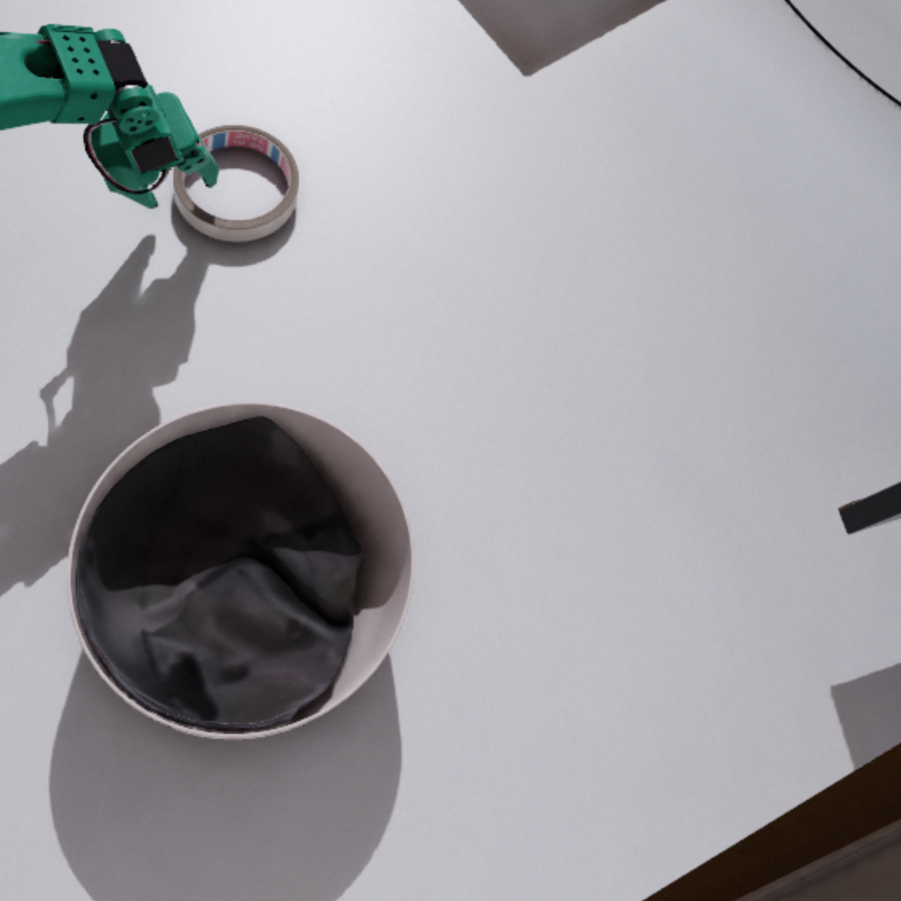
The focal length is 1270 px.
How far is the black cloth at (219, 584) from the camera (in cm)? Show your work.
Physical size ~ 18.2 cm
Opposite edges: (143, 457), (297, 713)
Size in the image = sqrt((297 - 143)**2 + (713 - 457)**2) = 299 px
Distance = focal length * physical size / size in the image = 1270 * 18.2 / 299 = 77.3 cm
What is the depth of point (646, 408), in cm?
94.9
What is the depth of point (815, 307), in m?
1.02
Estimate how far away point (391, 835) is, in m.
0.78
